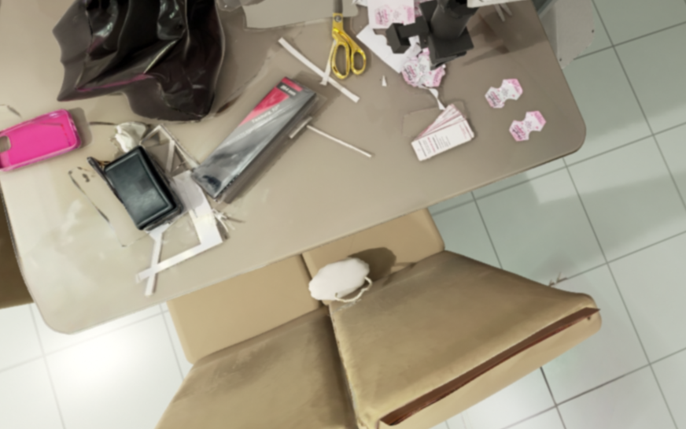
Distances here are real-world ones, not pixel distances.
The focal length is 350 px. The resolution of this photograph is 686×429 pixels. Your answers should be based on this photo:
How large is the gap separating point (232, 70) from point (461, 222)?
3.922ft

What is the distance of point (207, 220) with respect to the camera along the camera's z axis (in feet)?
2.252

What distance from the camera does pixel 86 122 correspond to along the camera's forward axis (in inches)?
27.55

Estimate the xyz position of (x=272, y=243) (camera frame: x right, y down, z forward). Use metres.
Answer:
(-0.139, 0.058, 0.691)

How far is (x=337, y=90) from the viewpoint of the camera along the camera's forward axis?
2.431 ft

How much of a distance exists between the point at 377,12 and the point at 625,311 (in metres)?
1.708

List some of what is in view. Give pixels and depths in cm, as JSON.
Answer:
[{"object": "pink phone case", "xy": [38, 146], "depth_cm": 68.5}, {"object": "black plastic bag", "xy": [149, 30], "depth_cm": 59.3}, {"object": "black zip wallet", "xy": [144, 190], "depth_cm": 65.5}]

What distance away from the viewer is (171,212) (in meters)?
0.655

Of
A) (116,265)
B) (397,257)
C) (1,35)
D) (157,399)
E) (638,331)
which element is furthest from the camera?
(638,331)

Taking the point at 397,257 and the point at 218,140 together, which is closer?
the point at 218,140

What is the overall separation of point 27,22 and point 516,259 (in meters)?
1.768

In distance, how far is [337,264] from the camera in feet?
3.202

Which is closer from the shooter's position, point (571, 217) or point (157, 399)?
point (157, 399)

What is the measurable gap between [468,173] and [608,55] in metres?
1.618

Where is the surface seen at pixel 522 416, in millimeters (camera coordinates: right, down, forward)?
(780, 878, 1488)

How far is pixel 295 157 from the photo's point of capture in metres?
0.716

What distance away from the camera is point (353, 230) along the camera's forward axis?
2.311 feet

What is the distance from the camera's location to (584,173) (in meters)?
1.652
